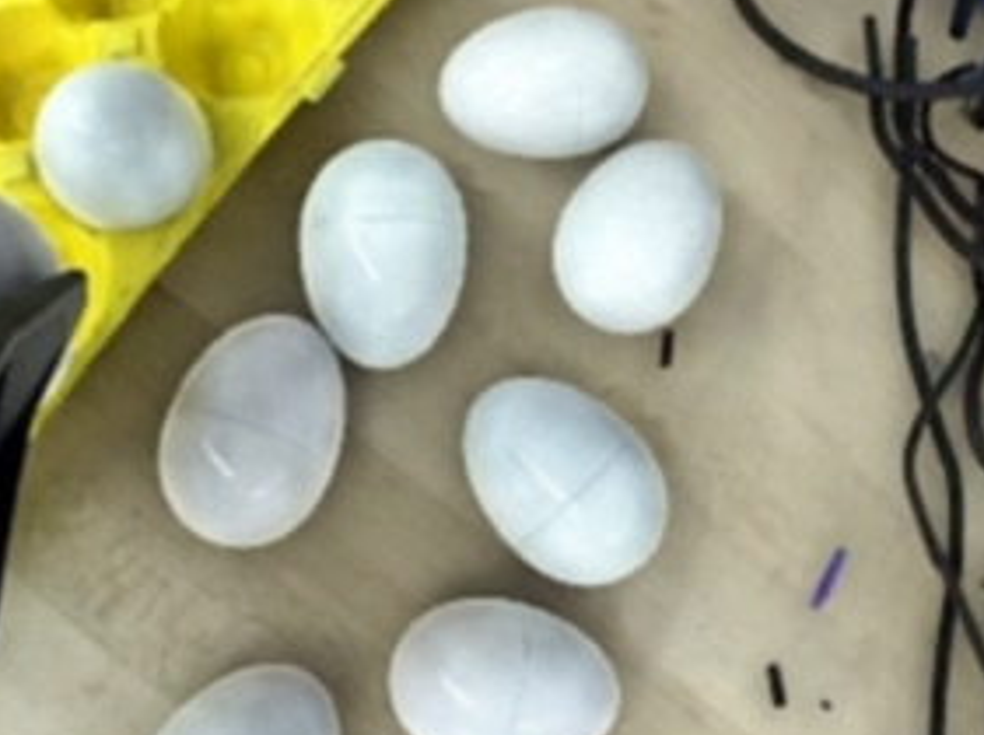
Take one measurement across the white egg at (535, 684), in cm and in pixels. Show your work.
Real size ≈ 5.9 cm
Edge pixels: (388, 684), (616, 684)
Size in the image = 616 − 388 = 228 px
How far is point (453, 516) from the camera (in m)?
0.273
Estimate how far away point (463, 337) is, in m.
0.281
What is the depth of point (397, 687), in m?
0.236
